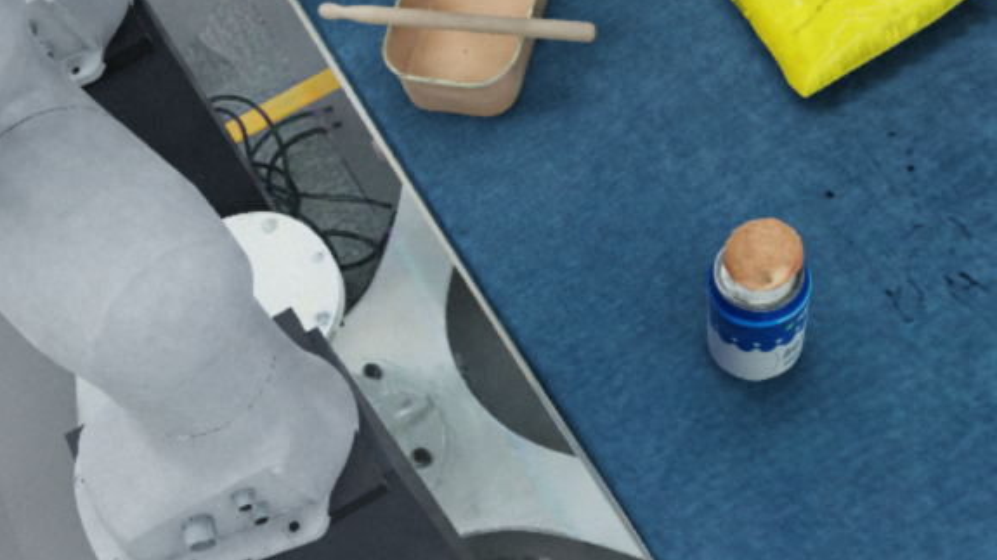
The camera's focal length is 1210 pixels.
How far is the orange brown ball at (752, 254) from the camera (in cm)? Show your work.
Real size ~ 4.8 cm
Endpoints: (723, 254), (802, 254)
Apparent size = 802 - 723 = 79 px
Depth = focal length * real size / apparent size = 1210 * 4.8 / 79 = 73.5 cm
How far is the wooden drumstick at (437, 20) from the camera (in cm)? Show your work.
Real size ~ 23.3 cm
Endpoints: (319, 11), (594, 32)
Apparent size = sqrt((594 - 319)**2 + (32 - 11)**2) = 276 px
Depth = focal length * real size / apparent size = 1210 * 23.3 / 276 = 102.1 cm
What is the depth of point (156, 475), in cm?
81.2
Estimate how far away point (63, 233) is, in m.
0.542
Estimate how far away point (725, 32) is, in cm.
99.5
